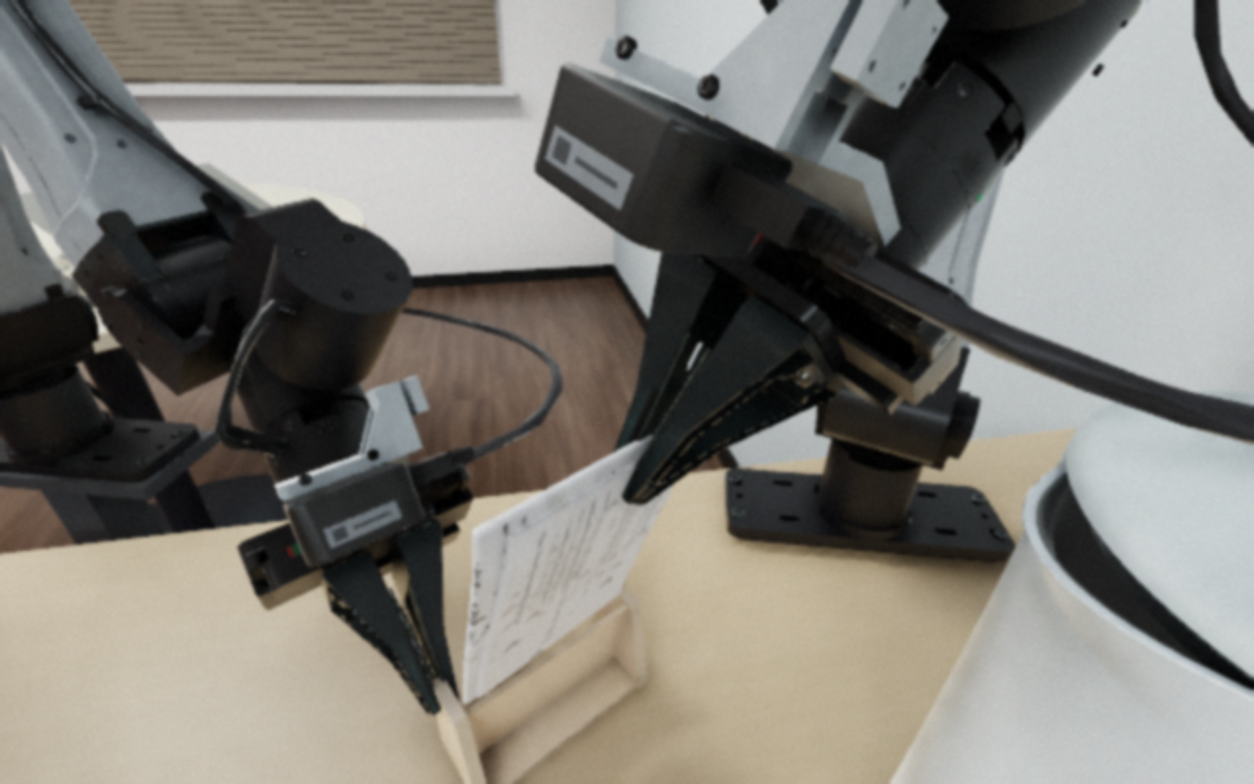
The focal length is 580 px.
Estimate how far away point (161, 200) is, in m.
0.287
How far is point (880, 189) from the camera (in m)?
0.132
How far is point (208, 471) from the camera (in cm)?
163.9
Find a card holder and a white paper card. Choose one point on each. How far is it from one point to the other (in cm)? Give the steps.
Card holder: pixel (516, 706), depth ~ 28.6 cm
White paper card: pixel (520, 604), depth ~ 20.1 cm
Difference in the image plane ~ 8.3 cm
Depth difference = 28.6 - 20.1 = 8.5 cm
Straight-line distance = sqrt(difference in the image plane**2 + depth difference**2) = sqrt(8.3**2 + 8.5**2) = 11.9 cm
